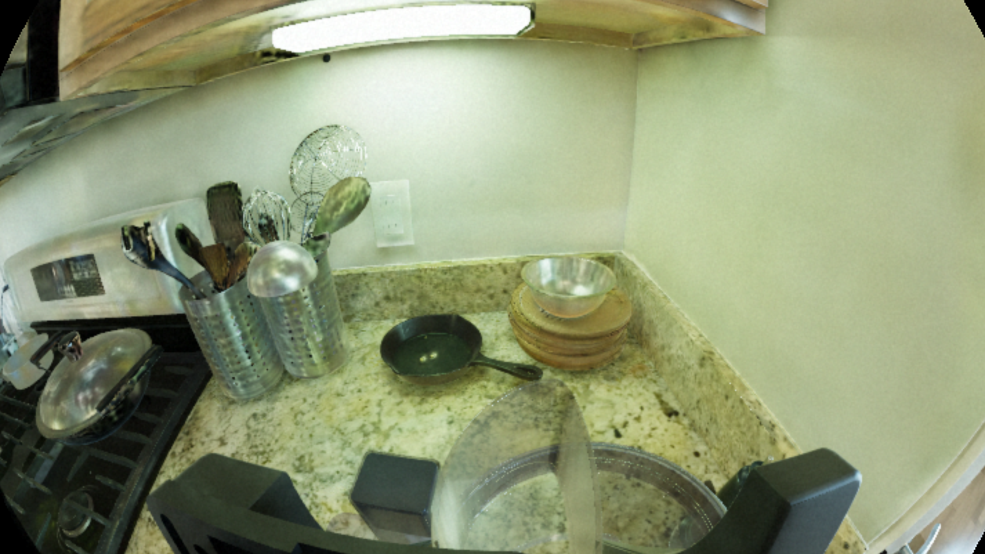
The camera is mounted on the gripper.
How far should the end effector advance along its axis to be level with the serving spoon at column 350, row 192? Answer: About 13.3 in along the axis.
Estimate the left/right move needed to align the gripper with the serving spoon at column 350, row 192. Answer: 8.2 in to the left, approximately.
